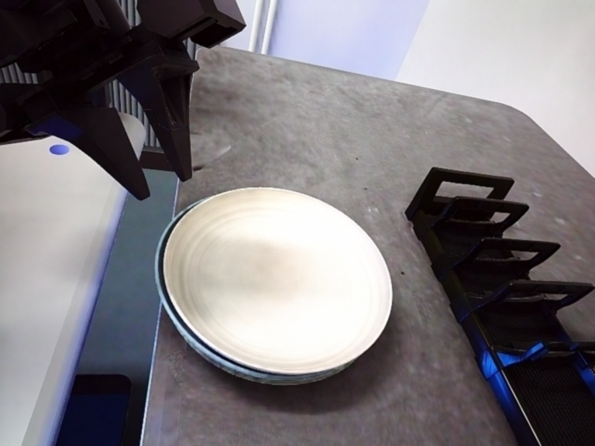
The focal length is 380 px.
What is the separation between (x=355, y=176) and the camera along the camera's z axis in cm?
54.4

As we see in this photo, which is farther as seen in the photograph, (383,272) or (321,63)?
(321,63)

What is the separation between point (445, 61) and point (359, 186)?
3.144 feet

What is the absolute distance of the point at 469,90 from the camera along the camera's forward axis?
3.692 feet

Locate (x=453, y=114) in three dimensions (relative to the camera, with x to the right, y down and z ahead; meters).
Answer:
(0.326, -0.226, 0.797)

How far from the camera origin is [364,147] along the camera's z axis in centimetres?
60.8

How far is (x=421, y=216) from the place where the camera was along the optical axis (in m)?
0.474

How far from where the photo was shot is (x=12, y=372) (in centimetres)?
26.2

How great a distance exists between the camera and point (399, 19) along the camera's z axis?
140.5cm

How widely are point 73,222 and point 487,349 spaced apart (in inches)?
16.06

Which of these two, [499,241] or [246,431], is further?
[499,241]

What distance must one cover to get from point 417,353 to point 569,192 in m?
0.518

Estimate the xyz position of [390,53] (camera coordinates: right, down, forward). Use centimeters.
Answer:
(36.2, -66.5, 149.0)

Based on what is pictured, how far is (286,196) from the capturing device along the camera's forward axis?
0.402 m

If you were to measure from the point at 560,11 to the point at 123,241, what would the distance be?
1361 millimetres

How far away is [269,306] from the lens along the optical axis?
12.70 inches
